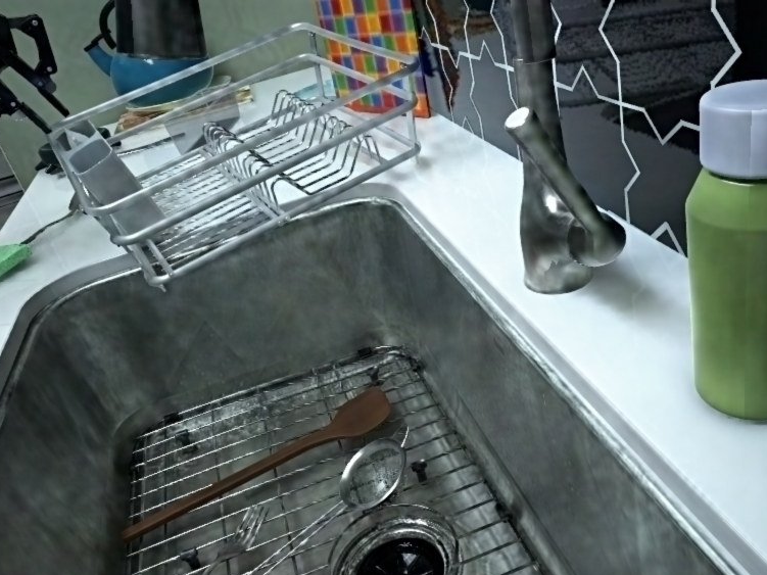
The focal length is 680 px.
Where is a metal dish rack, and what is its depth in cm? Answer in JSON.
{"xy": [266, 135], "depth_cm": 68.1}
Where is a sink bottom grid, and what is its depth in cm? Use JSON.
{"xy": [134, 470], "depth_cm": 78.3}
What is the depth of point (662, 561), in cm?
37.9
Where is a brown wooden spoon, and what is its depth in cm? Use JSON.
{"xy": [360, 414], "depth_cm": 78.0}
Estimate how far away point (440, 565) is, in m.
0.637
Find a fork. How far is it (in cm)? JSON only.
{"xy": [227, 548], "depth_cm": 64.8}
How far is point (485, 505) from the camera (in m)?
0.668
